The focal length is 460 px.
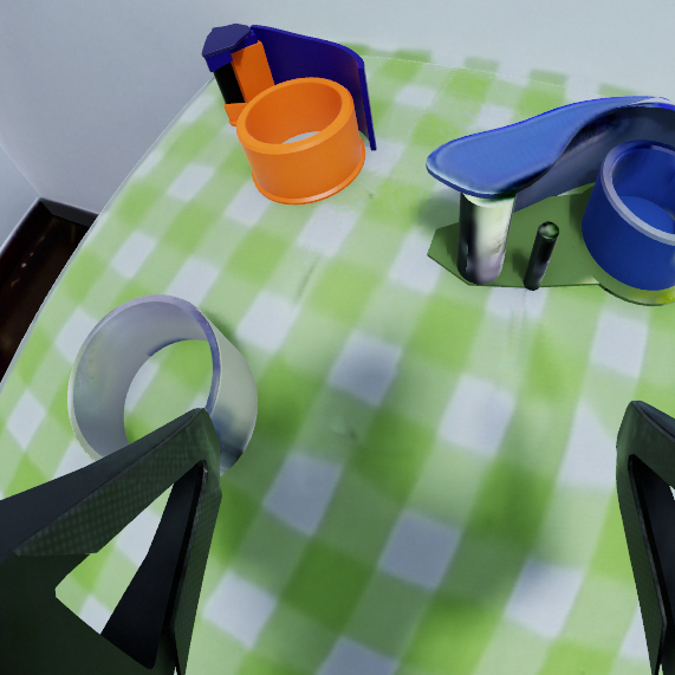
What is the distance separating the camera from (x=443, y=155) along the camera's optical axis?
17.8 cm

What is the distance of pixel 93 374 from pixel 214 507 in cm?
14.5

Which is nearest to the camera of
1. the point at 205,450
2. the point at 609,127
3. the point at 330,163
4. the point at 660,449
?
the point at 660,449

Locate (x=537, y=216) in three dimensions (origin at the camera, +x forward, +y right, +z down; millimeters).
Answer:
(230, 111, -65)

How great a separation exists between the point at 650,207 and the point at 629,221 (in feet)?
0.233

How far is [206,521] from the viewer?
96 mm

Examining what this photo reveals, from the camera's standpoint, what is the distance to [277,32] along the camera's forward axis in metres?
0.254

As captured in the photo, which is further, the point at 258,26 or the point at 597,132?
the point at 258,26

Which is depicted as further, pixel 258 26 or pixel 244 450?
pixel 258 26

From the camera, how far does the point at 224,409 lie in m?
0.184

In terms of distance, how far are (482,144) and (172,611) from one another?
19.7cm

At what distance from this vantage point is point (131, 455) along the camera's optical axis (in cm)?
7.8

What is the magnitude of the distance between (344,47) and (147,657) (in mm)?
286

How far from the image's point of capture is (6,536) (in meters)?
0.049

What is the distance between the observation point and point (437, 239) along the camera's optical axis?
0.236 meters

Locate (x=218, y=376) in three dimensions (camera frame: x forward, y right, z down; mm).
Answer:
(182, -48, 17)

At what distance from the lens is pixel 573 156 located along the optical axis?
208mm
